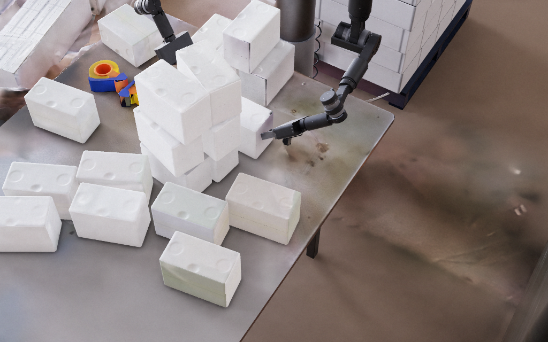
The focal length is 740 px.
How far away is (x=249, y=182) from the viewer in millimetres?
2413

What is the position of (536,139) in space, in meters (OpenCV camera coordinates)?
(1.355, -0.162, 3.795)

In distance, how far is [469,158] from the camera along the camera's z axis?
12.170ft

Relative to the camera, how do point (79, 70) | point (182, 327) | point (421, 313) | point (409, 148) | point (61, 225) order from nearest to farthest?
point (182, 327)
point (61, 225)
point (79, 70)
point (421, 313)
point (409, 148)

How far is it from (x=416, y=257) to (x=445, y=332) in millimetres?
380

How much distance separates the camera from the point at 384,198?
11.644 feet

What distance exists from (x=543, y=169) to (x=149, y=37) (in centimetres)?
206.2

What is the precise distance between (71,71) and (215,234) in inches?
41.30

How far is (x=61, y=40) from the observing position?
13.298 ft

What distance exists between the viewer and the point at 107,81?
9.269ft

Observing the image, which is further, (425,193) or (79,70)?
(425,193)

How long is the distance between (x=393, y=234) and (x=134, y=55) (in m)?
1.436

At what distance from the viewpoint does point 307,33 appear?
2.991 metres

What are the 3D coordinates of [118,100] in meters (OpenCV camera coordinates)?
(-0.603, -0.274, 2.842)

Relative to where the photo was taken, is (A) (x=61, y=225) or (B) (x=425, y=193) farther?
(B) (x=425, y=193)

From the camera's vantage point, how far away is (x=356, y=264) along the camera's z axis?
3321 millimetres

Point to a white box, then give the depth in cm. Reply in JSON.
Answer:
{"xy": [273, 40], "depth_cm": 277.8}

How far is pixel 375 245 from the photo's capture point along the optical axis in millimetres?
3383
